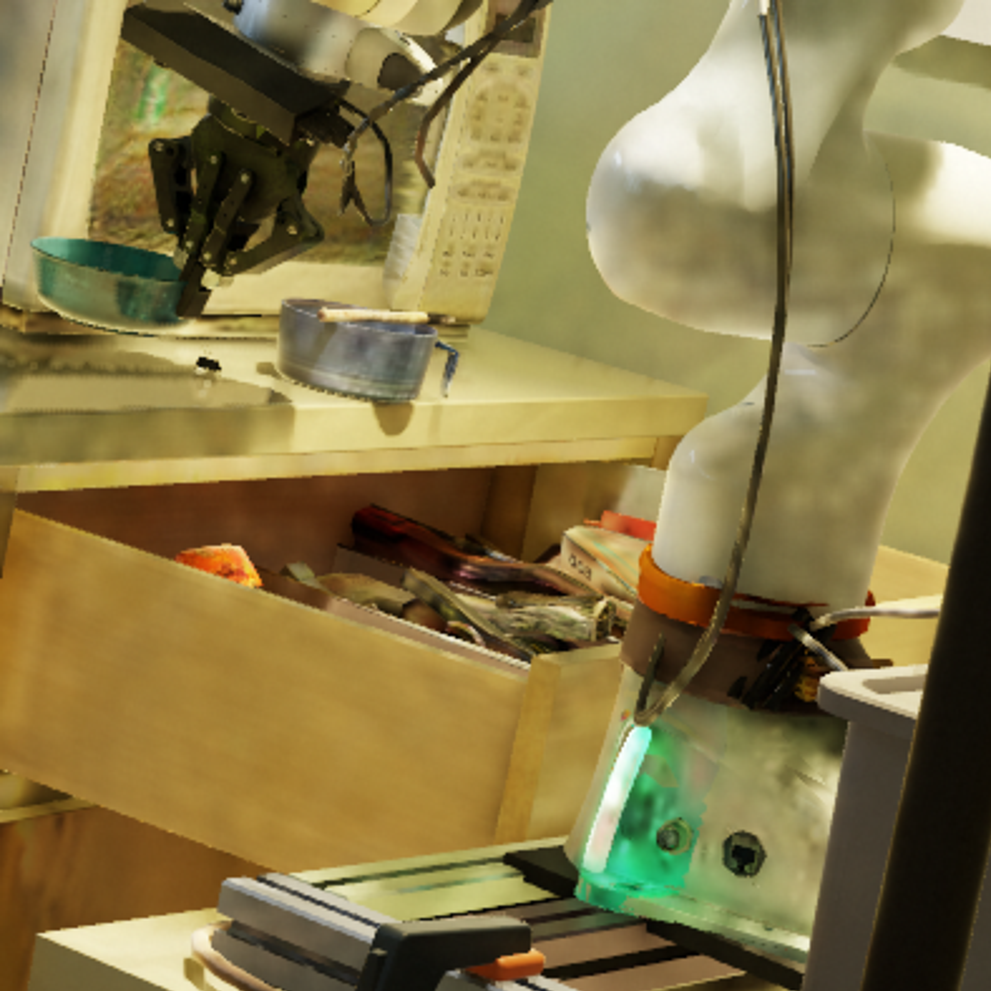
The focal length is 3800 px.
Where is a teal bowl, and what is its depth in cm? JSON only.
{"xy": [111, 290], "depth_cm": 233.5}
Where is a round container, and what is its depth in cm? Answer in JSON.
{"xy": [300, 343], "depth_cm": 252.9}
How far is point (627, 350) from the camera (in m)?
3.004
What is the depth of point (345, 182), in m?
2.172
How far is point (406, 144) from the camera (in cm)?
276.7
